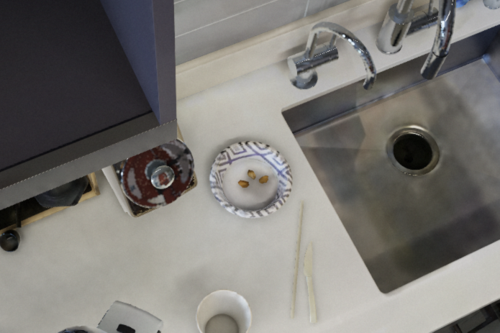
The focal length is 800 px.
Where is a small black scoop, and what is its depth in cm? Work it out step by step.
Position in the image: (11, 240)
Opposite edges: (2, 233), (17, 248)
Size in pixels = √((17 − 2)² + (248 − 233)²) = 21 px
Real size ≈ 3.9 cm
Distance from the camera = focal length × real size / size in pixels = 800 × 3.9 / 21 = 148.6 cm
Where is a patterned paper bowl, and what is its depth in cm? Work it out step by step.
Position in the image: (252, 202)
Opposite edges: (210, 179), (292, 179)
Size in pixels = 292 − 210 = 82 px
Real size ≈ 15.0 cm
Distance from the camera = focal length × real size / size in pixels = 800 × 15.0 / 82 = 146.3 cm
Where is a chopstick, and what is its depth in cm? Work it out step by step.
Position in the image: (300, 230)
Opposite edges: (291, 319), (302, 200)
Size in pixels = √((302 − 291)² + (319 − 200)²) = 120 px
Real size ≈ 21.9 cm
Distance from the camera = focal length × real size / size in pixels = 800 × 21.9 / 120 = 146.0 cm
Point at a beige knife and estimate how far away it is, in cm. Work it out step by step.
Position in the image: (308, 269)
Opposite edges: (307, 248), (311, 322)
Size in pixels = √((311 − 307)² + (322 − 248)²) = 74 px
Real size ≈ 13.1 cm
Distance from the camera = focal length × real size / size in pixels = 800 × 13.1 / 74 = 141.6 cm
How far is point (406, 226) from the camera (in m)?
1.638
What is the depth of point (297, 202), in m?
1.476
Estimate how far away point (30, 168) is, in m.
0.798
